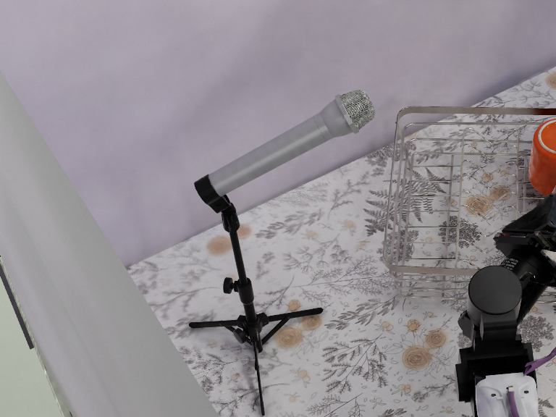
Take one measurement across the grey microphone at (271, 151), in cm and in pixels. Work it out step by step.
Physical span ~ 21.6 cm
Edges: (210, 182), (372, 101)
Span in the image = sqrt((372 - 210)**2 + (182 - 101)**2) = 181 px
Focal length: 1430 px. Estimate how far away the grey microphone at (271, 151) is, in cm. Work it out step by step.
Depth = focal length * physical span / span in the image = 1430 * 21.6 / 181 = 170.7 cm
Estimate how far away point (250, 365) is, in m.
1.986
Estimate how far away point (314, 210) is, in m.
2.161
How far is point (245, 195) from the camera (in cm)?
215.4
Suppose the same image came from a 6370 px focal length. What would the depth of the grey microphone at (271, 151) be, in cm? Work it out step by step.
Depth = focal length * physical span / span in the image = 6370 * 21.6 / 181 = 760.2 cm
